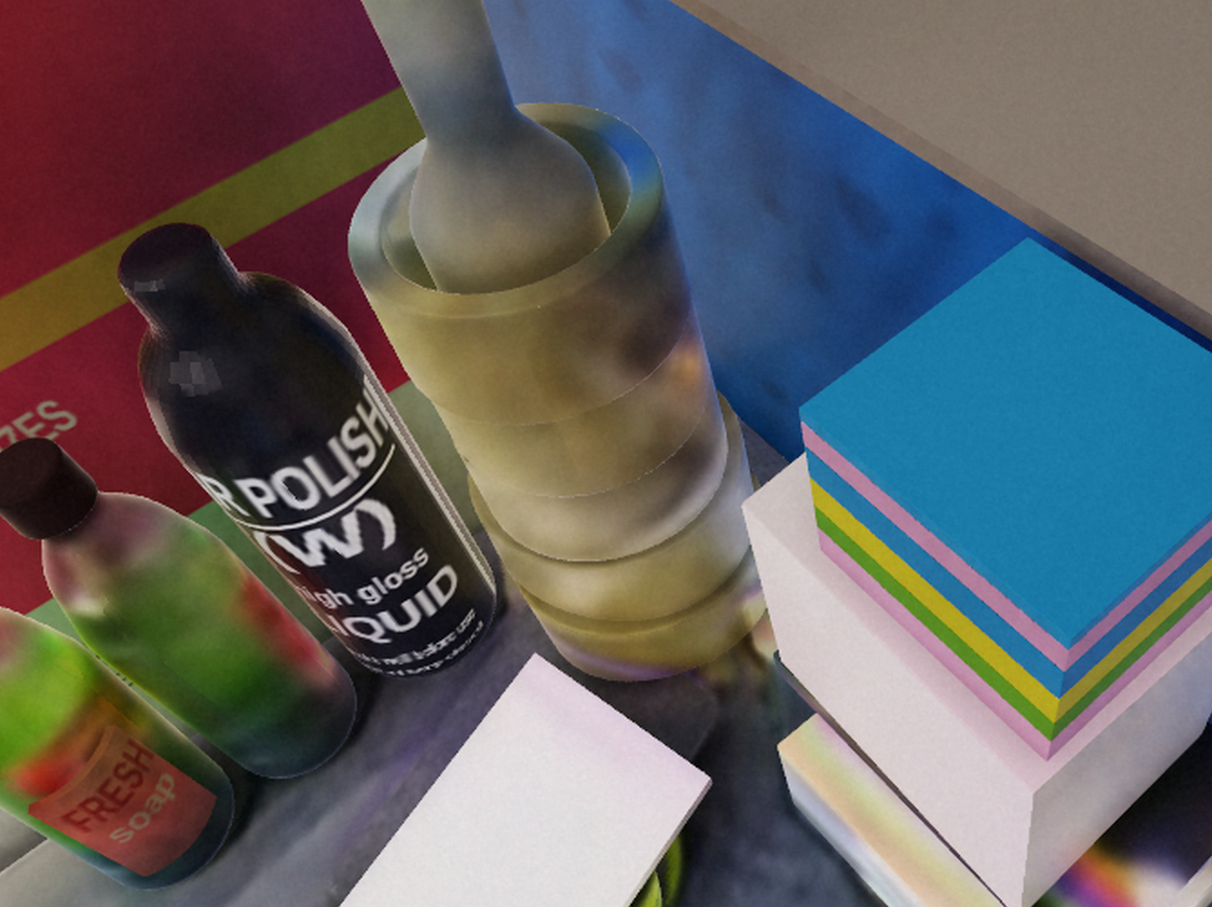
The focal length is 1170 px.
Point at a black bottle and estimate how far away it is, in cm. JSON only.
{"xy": [336, 449], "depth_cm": 41.5}
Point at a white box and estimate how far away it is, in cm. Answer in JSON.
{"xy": [946, 759], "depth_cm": 32.9}
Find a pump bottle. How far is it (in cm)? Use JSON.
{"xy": [475, 187], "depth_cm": 32.9}
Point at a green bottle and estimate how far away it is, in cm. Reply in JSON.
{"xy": [247, 665], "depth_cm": 45.1}
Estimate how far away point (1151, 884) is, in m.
0.37
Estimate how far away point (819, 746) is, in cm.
43.1
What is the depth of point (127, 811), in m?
0.44
